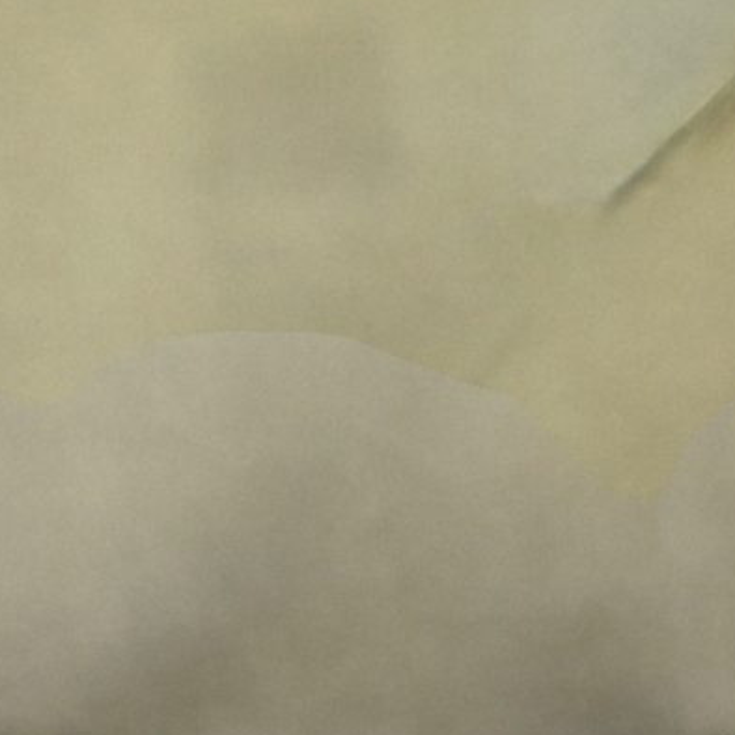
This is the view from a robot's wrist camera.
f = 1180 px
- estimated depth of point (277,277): 5.8 inches.
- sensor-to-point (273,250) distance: 5.8 inches.
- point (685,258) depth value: 5.8 inches.
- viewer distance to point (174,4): 5.6 inches.
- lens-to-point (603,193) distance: 5.7 inches.
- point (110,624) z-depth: 6.0 inches.
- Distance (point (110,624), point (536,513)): 2.3 inches.
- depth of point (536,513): 6.0 inches.
